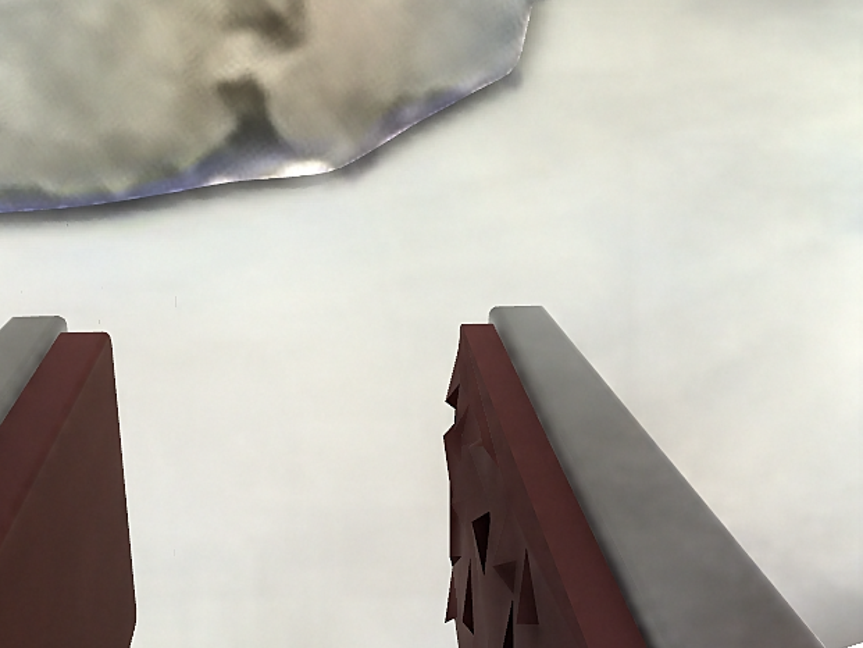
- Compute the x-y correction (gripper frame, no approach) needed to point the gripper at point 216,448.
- Go 2.1 cm left and 7.7 cm down.
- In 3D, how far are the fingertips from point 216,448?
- 19.7 cm away.
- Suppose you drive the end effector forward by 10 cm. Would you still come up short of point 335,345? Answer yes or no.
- yes
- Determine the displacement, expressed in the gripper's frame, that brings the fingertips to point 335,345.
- Move 0.7 cm right, 5.6 cm down and 19.2 cm forward.
